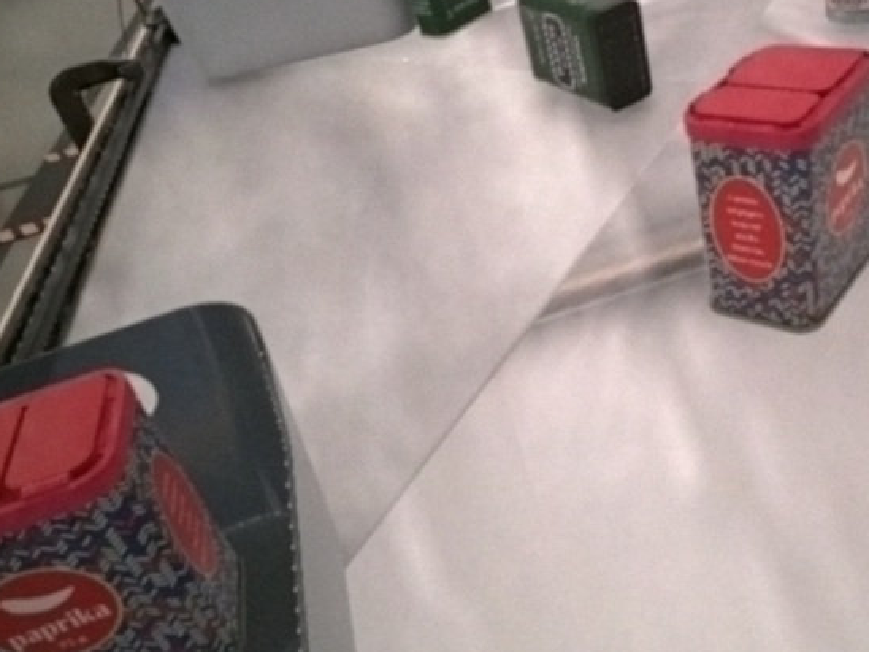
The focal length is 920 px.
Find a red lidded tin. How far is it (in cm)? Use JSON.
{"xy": [779, 180], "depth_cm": 29.3}
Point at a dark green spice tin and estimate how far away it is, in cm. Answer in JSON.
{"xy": [558, 26], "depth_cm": 51.0}
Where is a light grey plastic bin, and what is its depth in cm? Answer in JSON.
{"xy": [248, 19], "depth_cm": 68.9}
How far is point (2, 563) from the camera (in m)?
0.22
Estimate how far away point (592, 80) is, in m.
0.51
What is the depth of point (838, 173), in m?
0.31
